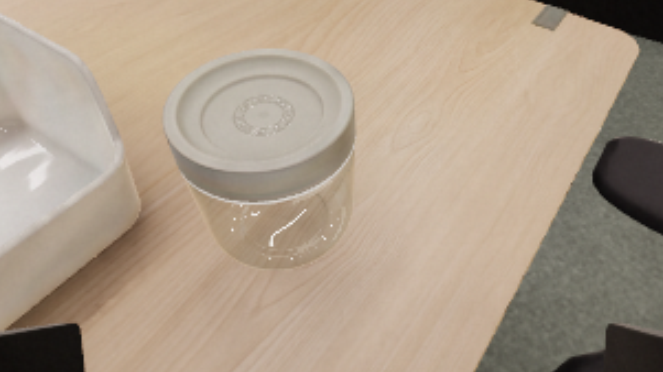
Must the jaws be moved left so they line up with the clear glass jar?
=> Yes.
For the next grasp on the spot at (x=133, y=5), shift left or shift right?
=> The answer is left.
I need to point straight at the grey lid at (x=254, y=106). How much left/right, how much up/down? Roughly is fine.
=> It needs 6cm to the left and 4cm up.
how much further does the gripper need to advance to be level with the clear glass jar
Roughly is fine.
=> 12cm.
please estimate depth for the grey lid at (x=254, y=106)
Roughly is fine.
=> Its depth is about 21cm.
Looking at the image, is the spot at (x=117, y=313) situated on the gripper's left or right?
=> Should be left.
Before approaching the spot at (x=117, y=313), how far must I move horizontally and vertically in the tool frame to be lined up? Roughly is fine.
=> It's 12cm to the left and 6cm down in the gripper's frame.
